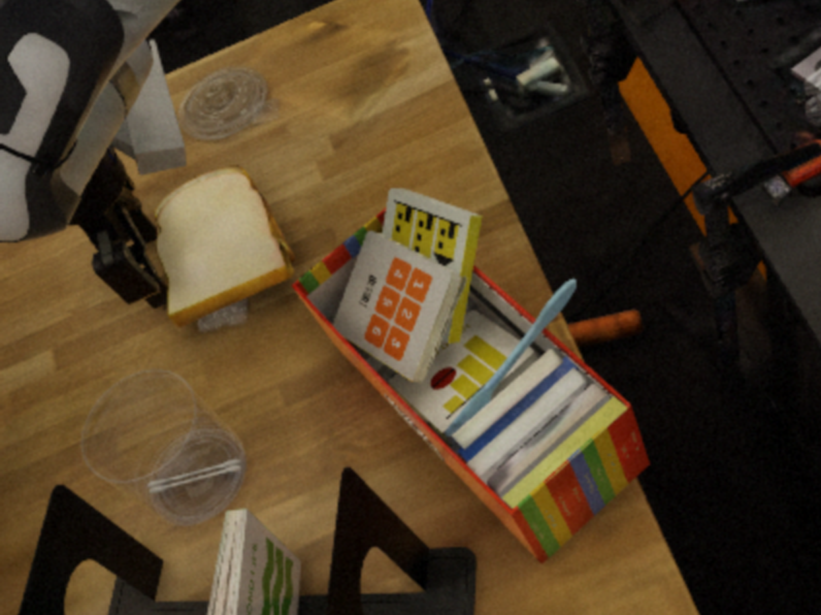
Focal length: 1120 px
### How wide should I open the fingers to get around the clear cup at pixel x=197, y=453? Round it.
About 9 centimetres

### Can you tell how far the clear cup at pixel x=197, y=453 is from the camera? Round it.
About 81 centimetres

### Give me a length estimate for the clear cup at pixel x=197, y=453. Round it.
About 13 centimetres

